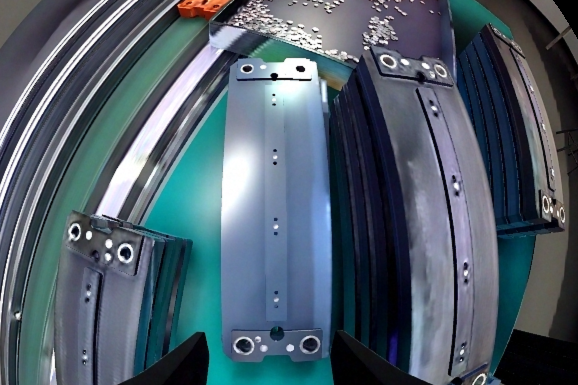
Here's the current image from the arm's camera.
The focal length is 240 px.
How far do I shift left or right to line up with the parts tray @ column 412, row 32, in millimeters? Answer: right 136 mm
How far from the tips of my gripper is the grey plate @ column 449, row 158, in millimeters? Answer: 99 mm
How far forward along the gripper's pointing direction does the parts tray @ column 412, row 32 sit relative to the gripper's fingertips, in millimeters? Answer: 131 mm
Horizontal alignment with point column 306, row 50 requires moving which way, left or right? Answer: right
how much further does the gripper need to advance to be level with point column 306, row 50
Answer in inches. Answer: 3.6 in
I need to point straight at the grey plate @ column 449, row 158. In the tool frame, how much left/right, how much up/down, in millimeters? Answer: right 71 mm, up 67 mm
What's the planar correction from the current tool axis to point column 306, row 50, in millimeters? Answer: right 24 mm, up 132 mm
